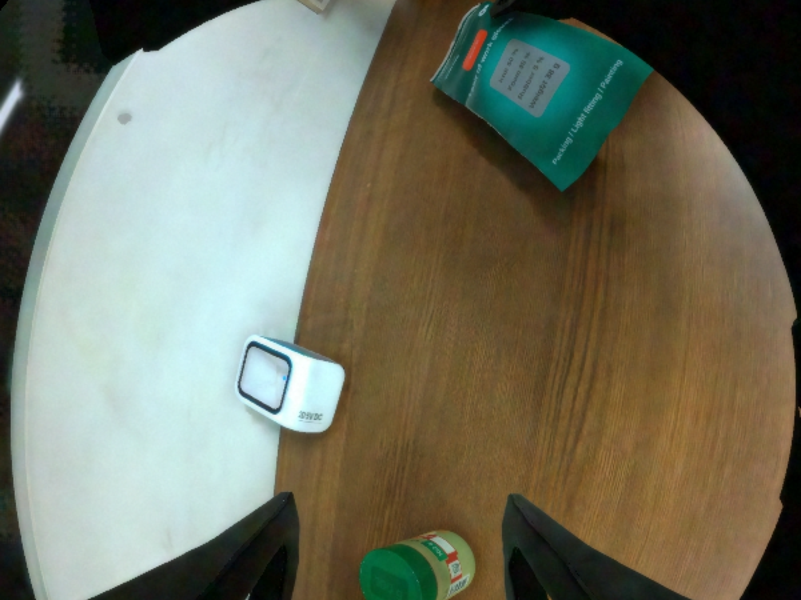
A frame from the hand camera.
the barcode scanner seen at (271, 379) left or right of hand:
left
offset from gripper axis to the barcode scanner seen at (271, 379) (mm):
left 180 / down 114
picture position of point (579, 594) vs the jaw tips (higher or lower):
lower
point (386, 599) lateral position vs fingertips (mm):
left 21
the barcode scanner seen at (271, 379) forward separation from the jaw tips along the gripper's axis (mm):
356
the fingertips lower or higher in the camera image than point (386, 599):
higher
